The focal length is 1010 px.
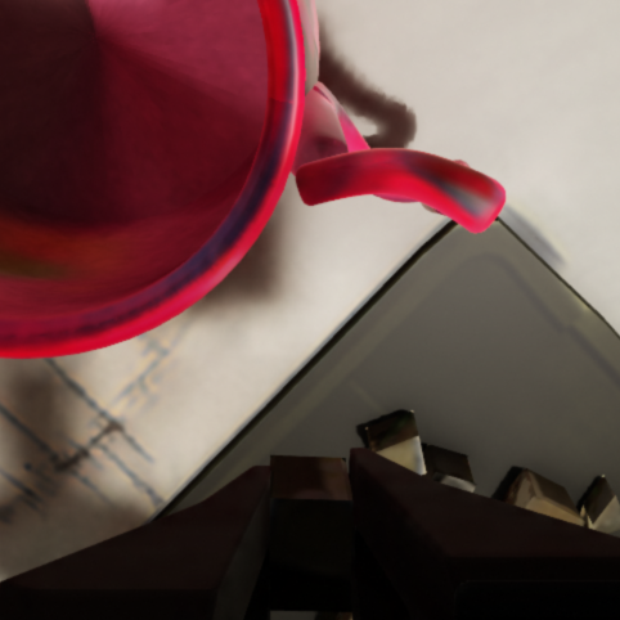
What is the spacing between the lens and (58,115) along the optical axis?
0.254 meters

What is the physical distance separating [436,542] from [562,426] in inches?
8.32

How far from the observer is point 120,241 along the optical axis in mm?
246

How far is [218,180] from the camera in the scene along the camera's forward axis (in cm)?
26.1

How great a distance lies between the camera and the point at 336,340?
27.7 cm

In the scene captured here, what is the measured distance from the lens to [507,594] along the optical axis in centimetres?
7.7

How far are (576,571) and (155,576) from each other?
3.5cm

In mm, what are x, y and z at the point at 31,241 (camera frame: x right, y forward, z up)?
(-66, 238, 16)

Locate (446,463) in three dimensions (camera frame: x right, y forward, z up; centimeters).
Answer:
(3.8, 28.0, -4.3)

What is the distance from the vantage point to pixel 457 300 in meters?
0.273

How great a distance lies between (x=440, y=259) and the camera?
26.9 cm

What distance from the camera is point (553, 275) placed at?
271mm

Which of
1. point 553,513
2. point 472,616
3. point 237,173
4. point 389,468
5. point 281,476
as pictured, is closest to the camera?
point 472,616

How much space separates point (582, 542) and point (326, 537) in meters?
0.067

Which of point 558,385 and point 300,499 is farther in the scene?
point 558,385

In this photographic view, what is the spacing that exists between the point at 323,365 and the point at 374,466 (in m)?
0.147

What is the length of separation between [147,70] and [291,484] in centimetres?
13.8

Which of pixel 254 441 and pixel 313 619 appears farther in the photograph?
pixel 313 619

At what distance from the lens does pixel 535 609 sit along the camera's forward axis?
7.8cm

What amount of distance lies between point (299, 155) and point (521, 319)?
0.127 m

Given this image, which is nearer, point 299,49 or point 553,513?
point 299,49

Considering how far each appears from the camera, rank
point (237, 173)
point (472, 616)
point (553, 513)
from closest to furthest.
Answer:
point (472, 616)
point (237, 173)
point (553, 513)

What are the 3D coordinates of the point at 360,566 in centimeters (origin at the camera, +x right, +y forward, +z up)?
(0.7, 14.2, -3.6)
